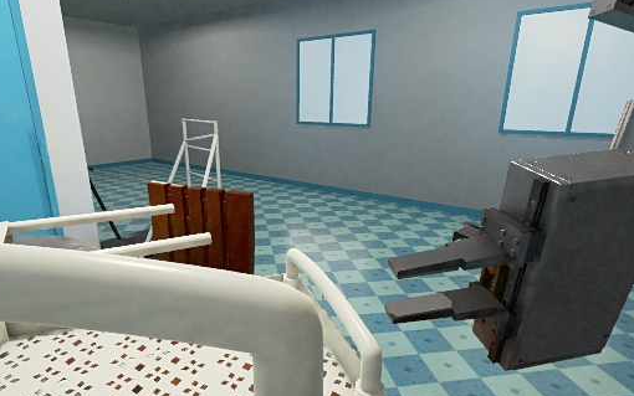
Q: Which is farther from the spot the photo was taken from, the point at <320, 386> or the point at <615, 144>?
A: The point at <615, 144>.
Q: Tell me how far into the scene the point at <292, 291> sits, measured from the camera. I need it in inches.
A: 2.7 in.
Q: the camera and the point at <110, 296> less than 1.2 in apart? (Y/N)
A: N.
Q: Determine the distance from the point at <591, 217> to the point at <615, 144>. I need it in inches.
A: 18.7 in.
